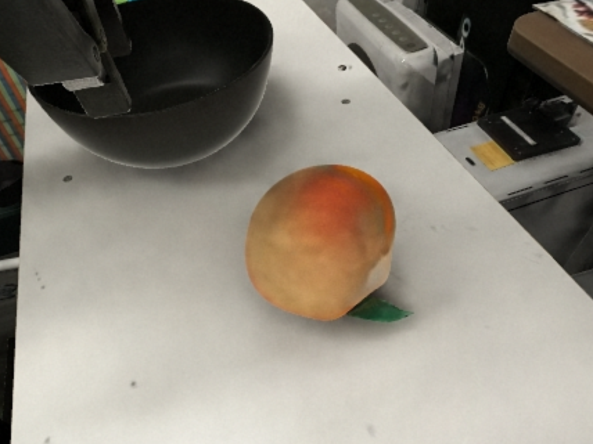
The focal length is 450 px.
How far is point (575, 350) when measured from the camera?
0.738 ft

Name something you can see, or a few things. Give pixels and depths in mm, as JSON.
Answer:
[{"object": "peach", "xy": [315, 234], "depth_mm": 192}]

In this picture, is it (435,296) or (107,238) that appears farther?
(107,238)

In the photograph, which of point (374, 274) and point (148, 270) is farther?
point (148, 270)

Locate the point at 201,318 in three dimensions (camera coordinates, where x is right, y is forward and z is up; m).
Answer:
(-0.052, 0.244, -0.053)

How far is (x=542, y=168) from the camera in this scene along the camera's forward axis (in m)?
0.932

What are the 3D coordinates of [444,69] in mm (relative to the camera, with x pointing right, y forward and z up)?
(363, 1182, 377)

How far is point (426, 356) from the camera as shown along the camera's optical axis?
22.5 cm

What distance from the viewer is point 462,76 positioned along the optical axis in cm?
137.8

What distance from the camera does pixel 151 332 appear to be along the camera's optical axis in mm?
239

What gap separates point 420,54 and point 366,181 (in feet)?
3.312

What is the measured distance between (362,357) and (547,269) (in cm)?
11.6

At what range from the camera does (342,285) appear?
201 mm

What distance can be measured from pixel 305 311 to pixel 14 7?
15.9 centimetres

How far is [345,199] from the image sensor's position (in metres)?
0.196

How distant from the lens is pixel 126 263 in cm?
27.2

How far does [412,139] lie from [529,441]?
0.209m

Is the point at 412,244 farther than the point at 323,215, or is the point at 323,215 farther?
the point at 412,244
